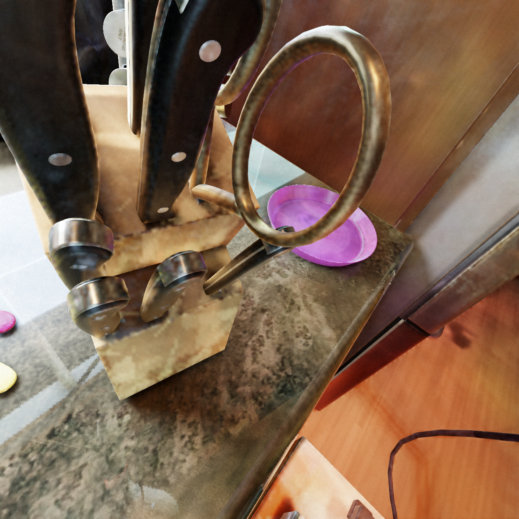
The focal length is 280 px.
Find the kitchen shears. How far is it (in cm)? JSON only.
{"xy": [327, 40], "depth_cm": 6.2}
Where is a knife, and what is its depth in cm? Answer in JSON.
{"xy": [165, 287], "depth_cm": 9.8}
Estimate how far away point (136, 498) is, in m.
0.211
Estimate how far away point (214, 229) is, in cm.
17.6
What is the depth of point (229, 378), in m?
0.283
